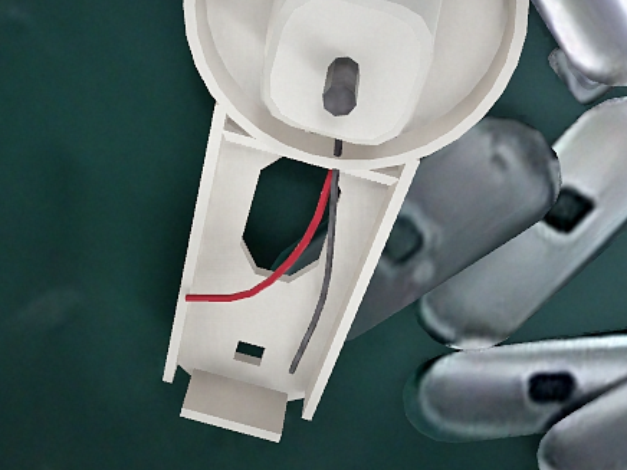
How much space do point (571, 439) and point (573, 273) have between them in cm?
3.1

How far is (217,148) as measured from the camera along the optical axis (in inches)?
5.67

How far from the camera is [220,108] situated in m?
0.141

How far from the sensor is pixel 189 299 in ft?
0.513

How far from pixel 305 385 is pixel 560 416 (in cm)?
4.7

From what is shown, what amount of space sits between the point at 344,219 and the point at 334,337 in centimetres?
1.9

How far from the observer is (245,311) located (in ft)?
0.545

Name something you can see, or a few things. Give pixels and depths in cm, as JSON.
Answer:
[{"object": "housing", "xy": [338, 58], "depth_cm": 11.7}]

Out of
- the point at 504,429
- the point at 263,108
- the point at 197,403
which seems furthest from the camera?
the point at 504,429

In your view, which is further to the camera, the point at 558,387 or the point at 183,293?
the point at 558,387

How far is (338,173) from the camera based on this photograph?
14.5 cm

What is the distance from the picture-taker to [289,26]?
0.116 meters

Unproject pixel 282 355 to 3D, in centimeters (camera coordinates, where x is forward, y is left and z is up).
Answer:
(17.0, 0.5, -2.0)

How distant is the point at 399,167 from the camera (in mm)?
148

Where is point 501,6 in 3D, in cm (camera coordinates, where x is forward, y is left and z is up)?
(13.5, -2.4, 3.0)

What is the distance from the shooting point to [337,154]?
0.144 meters

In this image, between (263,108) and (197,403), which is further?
(197,403)
